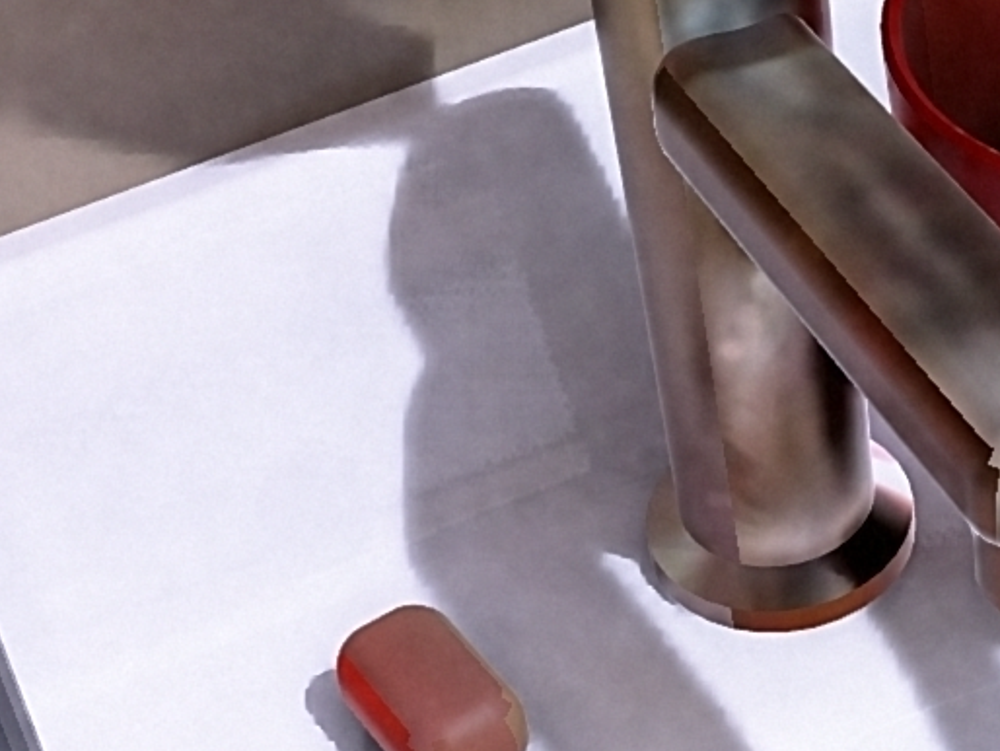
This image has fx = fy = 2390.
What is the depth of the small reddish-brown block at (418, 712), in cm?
38.9
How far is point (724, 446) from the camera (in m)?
0.382
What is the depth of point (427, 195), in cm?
40.7
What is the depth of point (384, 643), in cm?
39.0
